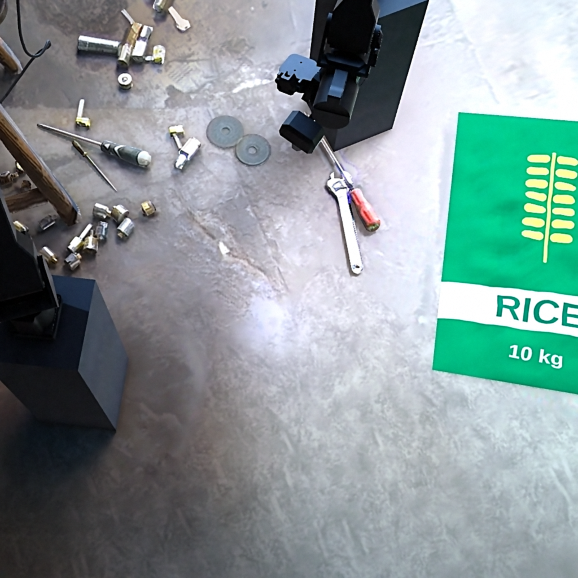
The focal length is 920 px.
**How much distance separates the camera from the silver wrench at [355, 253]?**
Looks like 1.84 meters.

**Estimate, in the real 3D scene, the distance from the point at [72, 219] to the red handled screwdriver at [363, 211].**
Somewhere around 0.58 meters.

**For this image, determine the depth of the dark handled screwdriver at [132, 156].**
I'd say 1.88 meters.

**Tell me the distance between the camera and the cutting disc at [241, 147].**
It's about 1.93 meters away.

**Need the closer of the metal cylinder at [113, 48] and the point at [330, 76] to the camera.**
That's the point at [330, 76].

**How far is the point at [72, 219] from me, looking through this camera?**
Depth: 1.83 meters.

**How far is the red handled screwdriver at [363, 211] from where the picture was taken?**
1.86 meters from the camera.

